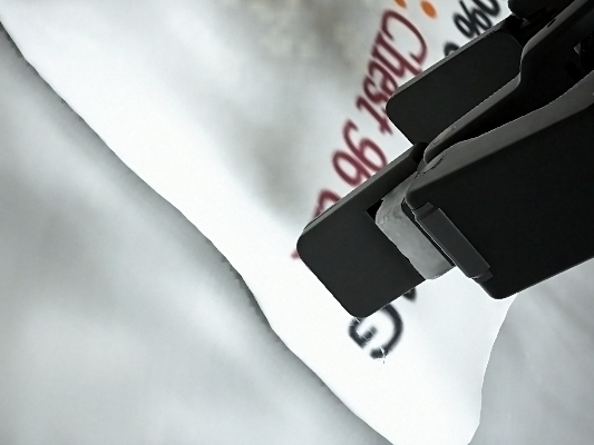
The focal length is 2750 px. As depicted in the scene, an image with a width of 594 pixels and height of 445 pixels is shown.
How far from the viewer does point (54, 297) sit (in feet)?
1.836

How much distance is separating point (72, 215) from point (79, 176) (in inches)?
0.44

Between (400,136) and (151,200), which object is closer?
(151,200)

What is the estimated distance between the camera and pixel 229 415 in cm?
58.1

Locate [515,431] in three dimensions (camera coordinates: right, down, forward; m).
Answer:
(0.052, 0.050, 0.654)

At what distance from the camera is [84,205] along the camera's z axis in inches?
22.83

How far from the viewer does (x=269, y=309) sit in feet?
1.958

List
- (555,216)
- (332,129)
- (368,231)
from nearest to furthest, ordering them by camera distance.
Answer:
(555,216)
(368,231)
(332,129)

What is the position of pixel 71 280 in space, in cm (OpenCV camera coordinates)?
(-4.6, 1.2, 56.6)

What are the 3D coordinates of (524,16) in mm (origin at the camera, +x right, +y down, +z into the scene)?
(47, -43, 569)

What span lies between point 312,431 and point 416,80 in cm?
8.0

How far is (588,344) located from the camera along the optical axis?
2.267 feet

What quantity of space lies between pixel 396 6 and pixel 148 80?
10.5cm

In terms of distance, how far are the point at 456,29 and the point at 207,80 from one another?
109 mm

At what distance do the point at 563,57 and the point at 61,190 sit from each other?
0.122 metres

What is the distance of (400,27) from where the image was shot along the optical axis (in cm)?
66.7

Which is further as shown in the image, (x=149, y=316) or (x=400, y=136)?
(x=400, y=136)

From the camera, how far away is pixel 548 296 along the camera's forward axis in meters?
0.689

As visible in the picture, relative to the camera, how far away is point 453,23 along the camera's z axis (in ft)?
2.258

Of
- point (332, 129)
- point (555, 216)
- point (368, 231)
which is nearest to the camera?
point (555, 216)

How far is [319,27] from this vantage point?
2.086 feet

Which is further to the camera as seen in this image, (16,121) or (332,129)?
(332,129)

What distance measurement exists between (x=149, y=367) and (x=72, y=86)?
0.205 feet
